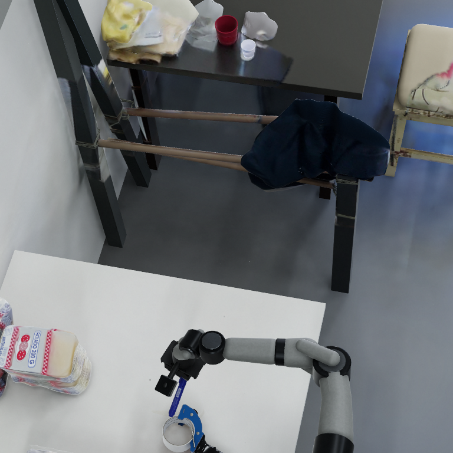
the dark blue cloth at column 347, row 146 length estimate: 0.4 m
